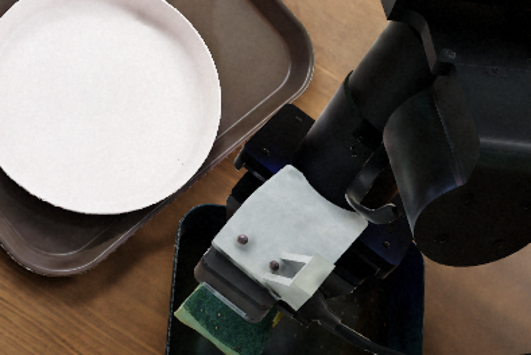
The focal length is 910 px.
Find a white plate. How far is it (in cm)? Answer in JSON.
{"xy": [116, 112], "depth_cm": 68.7}
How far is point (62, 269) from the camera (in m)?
0.642
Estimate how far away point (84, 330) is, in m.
0.651
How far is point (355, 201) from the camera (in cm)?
40.2
